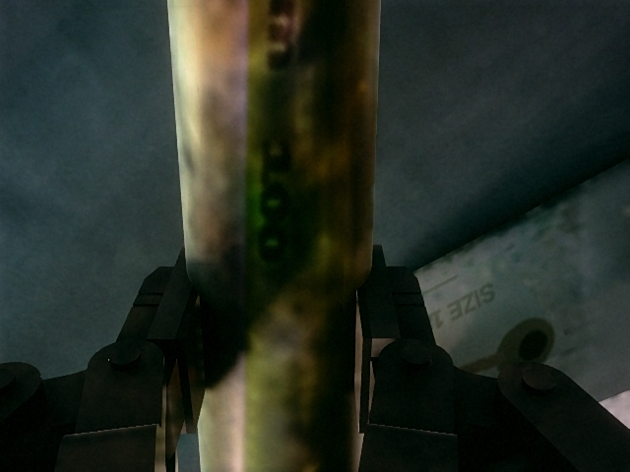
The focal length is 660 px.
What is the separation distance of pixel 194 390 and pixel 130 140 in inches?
6.39

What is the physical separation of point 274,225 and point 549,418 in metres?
0.053

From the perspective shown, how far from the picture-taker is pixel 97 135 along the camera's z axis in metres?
0.260

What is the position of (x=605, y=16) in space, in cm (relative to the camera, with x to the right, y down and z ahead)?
(10.3, -7.8, 23.3)

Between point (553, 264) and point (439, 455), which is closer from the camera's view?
point (439, 455)

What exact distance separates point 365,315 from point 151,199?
179 millimetres

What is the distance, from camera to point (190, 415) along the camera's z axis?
12.1 centimetres

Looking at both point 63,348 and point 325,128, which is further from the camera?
point 63,348

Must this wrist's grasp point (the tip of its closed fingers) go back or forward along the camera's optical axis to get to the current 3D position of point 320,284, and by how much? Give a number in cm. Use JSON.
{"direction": "back", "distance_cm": 2.5}

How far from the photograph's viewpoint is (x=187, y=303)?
12.3 cm

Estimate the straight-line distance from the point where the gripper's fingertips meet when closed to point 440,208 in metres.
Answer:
0.150

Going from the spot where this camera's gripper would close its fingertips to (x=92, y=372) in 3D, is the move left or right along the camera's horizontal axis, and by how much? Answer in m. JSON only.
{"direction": "left", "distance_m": 0.028}

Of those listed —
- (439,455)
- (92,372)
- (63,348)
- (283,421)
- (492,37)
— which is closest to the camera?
(439,455)

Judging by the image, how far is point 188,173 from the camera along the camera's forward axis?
119 mm

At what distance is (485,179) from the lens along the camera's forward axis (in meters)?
0.272

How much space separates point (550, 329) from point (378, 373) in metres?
0.142

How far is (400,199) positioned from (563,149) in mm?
68

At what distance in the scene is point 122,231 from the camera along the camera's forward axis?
288 mm

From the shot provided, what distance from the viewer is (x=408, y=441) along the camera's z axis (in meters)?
0.084

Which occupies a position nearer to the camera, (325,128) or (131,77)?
(325,128)

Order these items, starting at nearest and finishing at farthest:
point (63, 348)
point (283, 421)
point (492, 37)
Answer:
point (283, 421) → point (492, 37) → point (63, 348)

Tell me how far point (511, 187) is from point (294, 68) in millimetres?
190

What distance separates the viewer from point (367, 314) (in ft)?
0.393

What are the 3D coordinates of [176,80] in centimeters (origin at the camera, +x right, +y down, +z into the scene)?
(-2.4, -2.7, 11.6)

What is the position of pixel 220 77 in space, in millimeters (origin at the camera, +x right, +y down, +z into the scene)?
(-15, -26, 107)

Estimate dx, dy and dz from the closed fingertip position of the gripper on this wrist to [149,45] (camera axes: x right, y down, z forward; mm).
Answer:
(-53, -82, 94)

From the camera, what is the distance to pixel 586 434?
0.303ft
